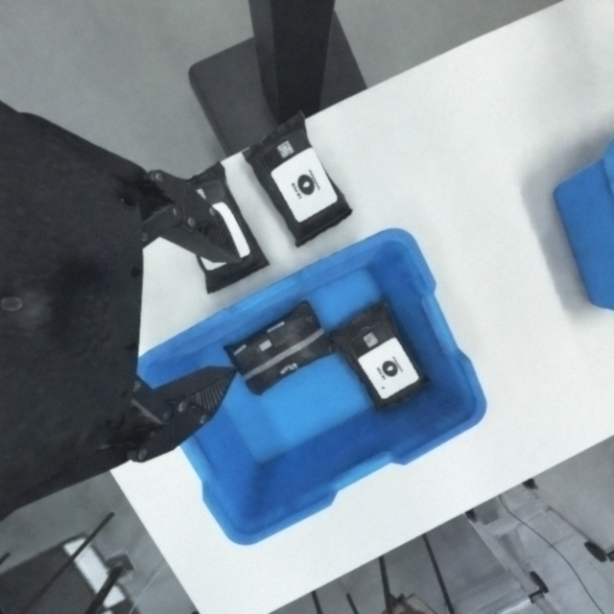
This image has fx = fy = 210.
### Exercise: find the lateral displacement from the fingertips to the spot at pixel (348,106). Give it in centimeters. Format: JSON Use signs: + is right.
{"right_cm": 11}

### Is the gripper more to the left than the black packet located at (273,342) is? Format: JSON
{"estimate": true}

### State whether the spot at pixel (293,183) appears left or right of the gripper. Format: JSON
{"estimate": "right"}

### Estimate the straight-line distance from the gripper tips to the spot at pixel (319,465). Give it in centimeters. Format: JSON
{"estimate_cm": 22}

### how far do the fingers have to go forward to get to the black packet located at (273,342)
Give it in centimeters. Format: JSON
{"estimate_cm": 6}

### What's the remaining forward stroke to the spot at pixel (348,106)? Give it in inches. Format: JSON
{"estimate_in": 3}

